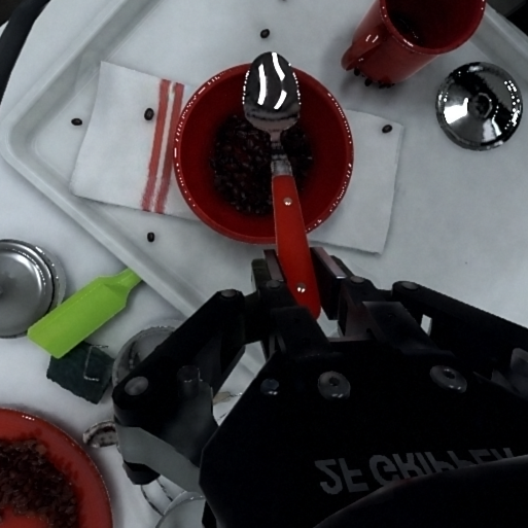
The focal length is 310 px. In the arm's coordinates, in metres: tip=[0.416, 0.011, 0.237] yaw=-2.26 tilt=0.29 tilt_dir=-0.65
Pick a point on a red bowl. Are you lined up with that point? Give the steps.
Red bowl: pixel (194, 129)
Spot straight below the gripper: (259, 242)
Error right in the picture ≈ -0.062 m
Error up in the picture ≈ 0.113 m
Picture right, in the arm's axes = (cos(yaw), sin(yaw)) = (cos(-2.26), sin(-2.26)) = (-0.636, -0.772)
Picture up, in the arm's axes = (-sin(yaw), cos(yaw)) = (0.772, -0.636)
Move = error right × picture right + error up × picture up = -0.062 × (-0.636, -0.772) + 0.113 × (0.772, -0.636) = (0.127, -0.024) m
New position = tip + move = (0.416, 0.011) + (0.127, -0.024) = (0.543, -0.013) m
Length of the move = √(0.127² + (-0.024)²) = 0.129 m
Lined up (within 0.02 m)? 0.129 ≥ 0.02, so no
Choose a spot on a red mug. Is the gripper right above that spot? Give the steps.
Red mug: pixel (455, 6)
Spot straight below the gripper: (259, 242)
Error right in the picture ≈ 0.185 m
Error up in the picture ≈ 0.217 m
Picture right, in the arm's axes = (cos(yaw), sin(yaw)) = (cos(-2.26), sin(-2.26)) = (-0.636, -0.772)
Picture up, in the arm's axes = (-sin(yaw), cos(yaw)) = (0.772, -0.636)
Move = error right × picture right + error up × picture up = 0.185 × (-0.636, -0.772) + 0.217 × (0.772, -0.636) = (0.050, -0.281) m
New position = tip + move = (0.416, 0.011) + (0.050, -0.281) = (0.466, -0.270) m
Length of the move = √(0.050² + (-0.281)²) = 0.285 m
Lined up (within 0.02 m)? 0.285 ≥ 0.02, so no
